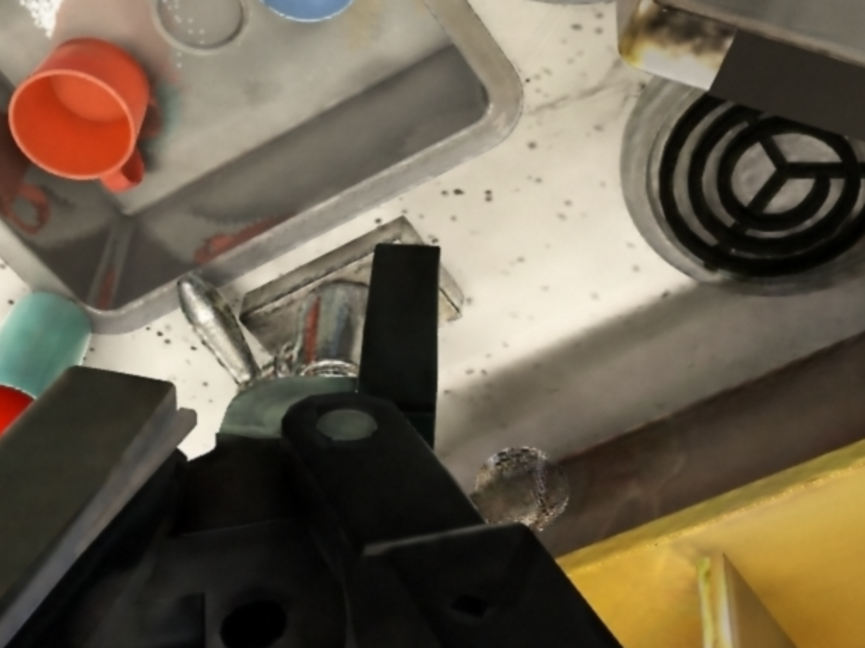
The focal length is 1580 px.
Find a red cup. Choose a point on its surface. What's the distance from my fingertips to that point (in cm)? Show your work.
Where the fingertips would meet: pixel (677, 306), depth ≈ 17.4 cm
Red cup: pixel (76, 130), depth ≈ 74.9 cm
Forward = object depth - fingertip depth = 74.9 - 17.4 = 57.5 cm
Right of the fingertips ≈ -18.5 cm
Down from the fingertips ≈ -7.4 cm
Distance = √(forward² + right² + down²) = √(57.5² + (-18.5)² + (-7.4)²) = 60.9 cm
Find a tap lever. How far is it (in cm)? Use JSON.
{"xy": [210, 305], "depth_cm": 69.7}
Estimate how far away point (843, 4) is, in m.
0.188
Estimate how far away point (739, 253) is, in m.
0.685
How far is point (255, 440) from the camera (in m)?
0.133
